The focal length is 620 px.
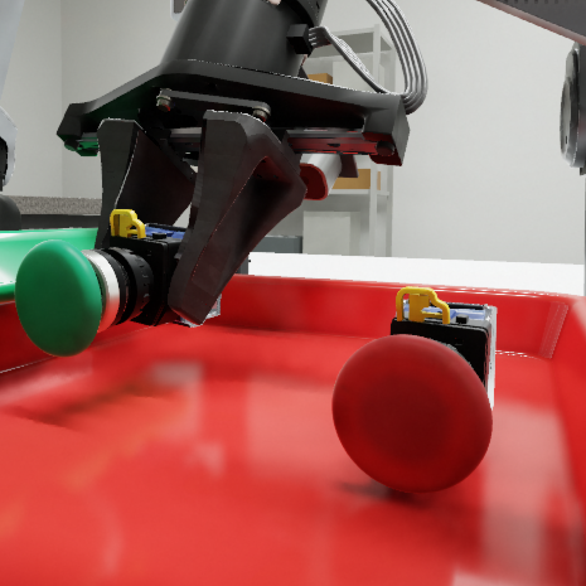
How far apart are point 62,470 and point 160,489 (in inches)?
1.14

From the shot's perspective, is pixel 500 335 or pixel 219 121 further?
pixel 500 335

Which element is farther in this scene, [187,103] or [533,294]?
[533,294]

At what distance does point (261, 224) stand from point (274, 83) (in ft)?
0.175

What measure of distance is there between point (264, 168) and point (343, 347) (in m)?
0.118

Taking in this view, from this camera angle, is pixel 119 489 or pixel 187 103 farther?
pixel 187 103

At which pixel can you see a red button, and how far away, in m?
(421, 369), 0.144 m

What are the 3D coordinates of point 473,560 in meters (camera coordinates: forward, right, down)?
(0.128, 0.035, 0.052)

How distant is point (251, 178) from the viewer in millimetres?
242

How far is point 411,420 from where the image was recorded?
0.146m

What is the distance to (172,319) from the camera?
0.753 ft

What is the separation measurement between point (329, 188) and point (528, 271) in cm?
61.2

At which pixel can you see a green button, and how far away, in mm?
(114,285), 195 mm

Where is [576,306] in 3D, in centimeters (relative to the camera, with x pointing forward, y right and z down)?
(28.4, 12.5, 0.5)

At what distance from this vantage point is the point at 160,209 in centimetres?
25.5

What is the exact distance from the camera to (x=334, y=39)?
243 millimetres

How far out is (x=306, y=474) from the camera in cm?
16.5

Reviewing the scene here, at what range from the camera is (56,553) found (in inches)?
4.84

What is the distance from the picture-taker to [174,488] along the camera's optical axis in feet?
0.504
